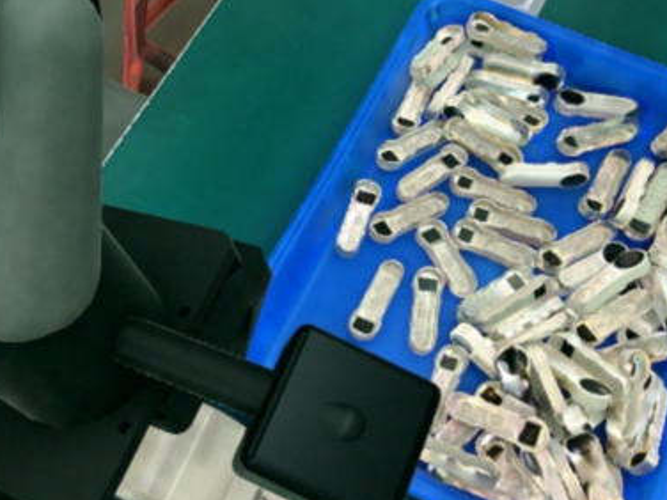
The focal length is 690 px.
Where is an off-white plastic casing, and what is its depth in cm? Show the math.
Position in the image: (467, 62)
Opposite edges: (426, 118), (471, 58)
Size in the image = √((471 - 426)² + (118 - 58)²) = 75 px
True size ≈ 5.2 cm
Distance = focal length · true size / size in the image = 690 · 5.2 / 75 = 47.8 cm
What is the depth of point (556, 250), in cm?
43.2
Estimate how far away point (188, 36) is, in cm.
141.7
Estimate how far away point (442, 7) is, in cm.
48.0
